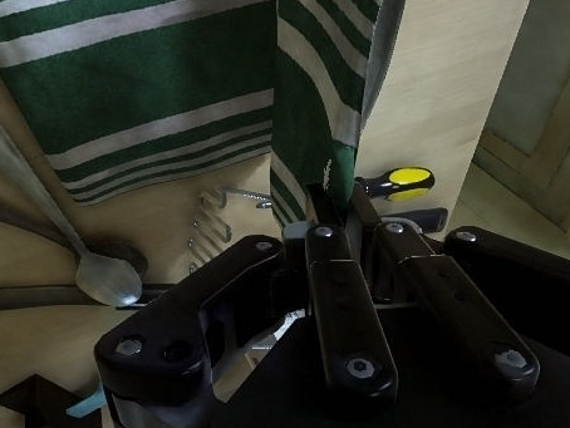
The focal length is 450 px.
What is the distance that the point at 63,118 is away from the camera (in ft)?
0.84

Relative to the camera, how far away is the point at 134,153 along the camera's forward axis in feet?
0.96

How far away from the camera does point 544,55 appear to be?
2.749ft

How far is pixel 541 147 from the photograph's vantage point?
891 mm

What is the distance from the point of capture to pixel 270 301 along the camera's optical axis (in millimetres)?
122

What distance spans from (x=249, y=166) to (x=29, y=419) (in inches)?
12.76

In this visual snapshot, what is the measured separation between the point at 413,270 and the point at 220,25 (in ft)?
0.71

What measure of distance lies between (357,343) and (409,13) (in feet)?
1.03

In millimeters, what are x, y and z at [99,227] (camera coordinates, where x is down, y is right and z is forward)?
(11, -139, 322)

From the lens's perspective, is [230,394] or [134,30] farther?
[230,394]

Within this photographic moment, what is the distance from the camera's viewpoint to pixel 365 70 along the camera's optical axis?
14.6 centimetres

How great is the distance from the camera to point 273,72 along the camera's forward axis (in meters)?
0.30

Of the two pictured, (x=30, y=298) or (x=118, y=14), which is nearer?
(x=118, y=14)

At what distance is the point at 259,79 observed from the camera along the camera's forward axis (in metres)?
0.30

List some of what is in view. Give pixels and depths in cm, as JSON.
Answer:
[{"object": "spoon", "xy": [117, 283], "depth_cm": 32.5}]

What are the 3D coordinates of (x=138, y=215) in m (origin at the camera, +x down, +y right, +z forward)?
(0.002, -0.112, 0.332)

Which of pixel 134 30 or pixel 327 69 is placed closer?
pixel 327 69

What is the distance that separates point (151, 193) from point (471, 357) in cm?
28.3
